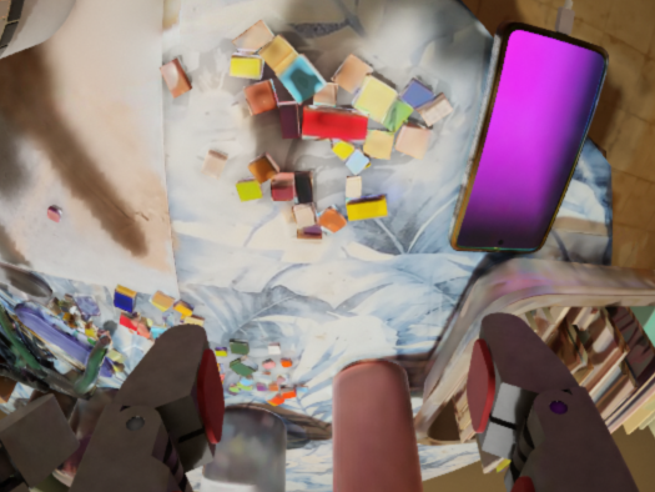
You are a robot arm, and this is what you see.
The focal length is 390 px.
Prompt: Depth to the phone at pixel (532,64), please. In metres, please. Round it. Answer in JSON.
Response: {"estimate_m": 0.19}

Prompt: Work out how far the green handled tile nippers at pixel (70,378) is from the camera's viewpoint. In metres, please. Round it. Answer in JSON.
Response: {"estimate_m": 0.39}

Prompt: Checking: how far is the pink bottle at pixel (362,471) from my camera right now, in metres? Round it. Answer in JSON.
Response: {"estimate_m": 0.27}

Prompt: Give me the depth of the tile container at pixel (636,289). In metres, please. Round it. Answer in JSON.
Response: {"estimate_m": 0.24}

